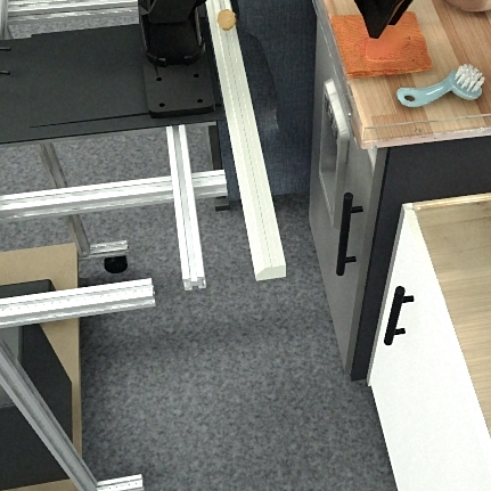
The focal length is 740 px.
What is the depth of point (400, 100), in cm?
80.9
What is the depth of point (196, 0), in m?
0.739
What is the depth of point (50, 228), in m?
1.439
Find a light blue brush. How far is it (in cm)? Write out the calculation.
Position in the image: (457, 79)
Opposite edges: (404, 105), (481, 76)
Apparent size = sqrt((481 - 404)**2 + (105 - 76)**2) = 82 px
Physical size ~ 9.6 cm
Distance from the camera = focal length * physical size / apparent size = 740 * 9.6 / 82 = 86.6 cm
